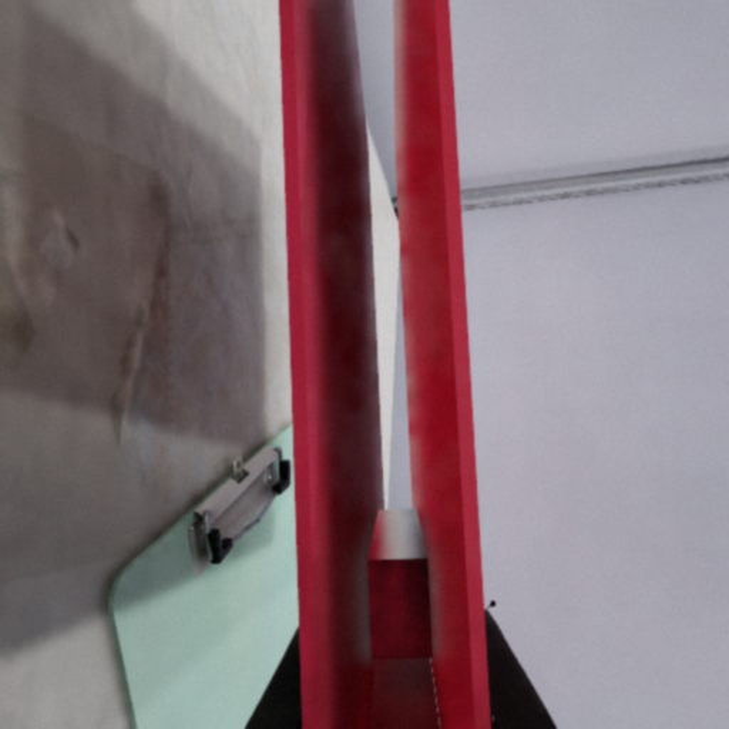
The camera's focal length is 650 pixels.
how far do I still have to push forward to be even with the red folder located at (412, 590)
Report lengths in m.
0.054

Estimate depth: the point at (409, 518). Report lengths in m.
0.240

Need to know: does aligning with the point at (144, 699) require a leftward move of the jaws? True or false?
true

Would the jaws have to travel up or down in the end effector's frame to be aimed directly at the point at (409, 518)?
down

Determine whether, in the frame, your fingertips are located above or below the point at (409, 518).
below

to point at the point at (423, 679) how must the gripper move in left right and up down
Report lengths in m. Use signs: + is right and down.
0.010, 0.072

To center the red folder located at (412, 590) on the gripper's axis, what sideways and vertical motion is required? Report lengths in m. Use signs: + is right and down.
0.007, 0.050

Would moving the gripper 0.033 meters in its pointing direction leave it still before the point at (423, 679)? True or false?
true

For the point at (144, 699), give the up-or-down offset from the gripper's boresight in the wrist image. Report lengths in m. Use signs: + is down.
0.155

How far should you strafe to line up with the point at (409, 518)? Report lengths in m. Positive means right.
0.010

